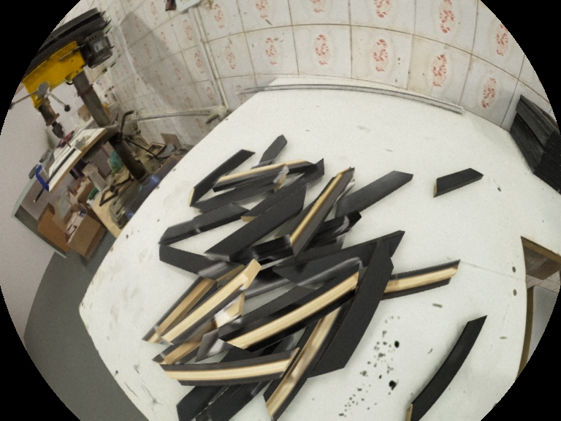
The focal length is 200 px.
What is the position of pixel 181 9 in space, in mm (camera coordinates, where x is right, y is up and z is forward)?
(-325, 661, 356)

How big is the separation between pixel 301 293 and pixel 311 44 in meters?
0.56

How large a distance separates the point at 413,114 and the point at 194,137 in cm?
98.4

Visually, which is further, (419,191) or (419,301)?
(419,191)

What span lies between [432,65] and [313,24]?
307 mm

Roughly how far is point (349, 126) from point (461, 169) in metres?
0.19

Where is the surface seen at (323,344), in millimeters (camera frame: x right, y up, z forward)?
(31, -99, 122)

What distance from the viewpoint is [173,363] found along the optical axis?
0.418 feet

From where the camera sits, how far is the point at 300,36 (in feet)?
1.25

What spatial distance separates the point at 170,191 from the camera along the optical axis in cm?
27.6

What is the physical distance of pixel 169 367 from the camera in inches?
4.40

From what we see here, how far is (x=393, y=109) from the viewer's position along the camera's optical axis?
0.32 m

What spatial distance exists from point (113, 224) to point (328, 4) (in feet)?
4.43

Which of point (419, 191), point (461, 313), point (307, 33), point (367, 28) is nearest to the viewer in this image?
point (461, 313)

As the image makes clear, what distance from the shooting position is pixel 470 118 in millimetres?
287

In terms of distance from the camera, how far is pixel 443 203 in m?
0.18

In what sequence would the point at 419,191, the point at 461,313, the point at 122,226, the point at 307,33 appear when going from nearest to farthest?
1. the point at 461,313
2. the point at 419,191
3. the point at 307,33
4. the point at 122,226

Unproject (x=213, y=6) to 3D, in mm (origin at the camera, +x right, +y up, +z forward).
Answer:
(-201, 613, 353)

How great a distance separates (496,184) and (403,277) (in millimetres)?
257

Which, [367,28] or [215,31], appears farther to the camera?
[215,31]

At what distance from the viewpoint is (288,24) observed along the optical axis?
14.24 inches

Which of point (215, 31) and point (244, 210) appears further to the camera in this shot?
point (215, 31)

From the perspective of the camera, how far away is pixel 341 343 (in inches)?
4.62
